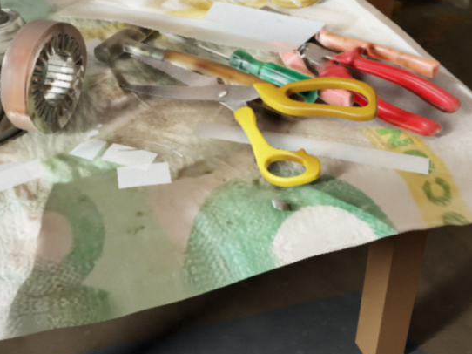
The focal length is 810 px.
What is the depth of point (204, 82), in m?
0.710
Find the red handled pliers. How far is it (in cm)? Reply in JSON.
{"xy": [308, 55], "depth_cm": 75.1}
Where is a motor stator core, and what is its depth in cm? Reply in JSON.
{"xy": [47, 105], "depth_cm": 65.1}
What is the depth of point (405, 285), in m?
0.781
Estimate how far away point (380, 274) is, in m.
0.779
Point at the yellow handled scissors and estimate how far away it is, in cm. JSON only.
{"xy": [200, 85], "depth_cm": 70.9}
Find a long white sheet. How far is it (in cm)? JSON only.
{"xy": [222, 24], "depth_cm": 80.0}
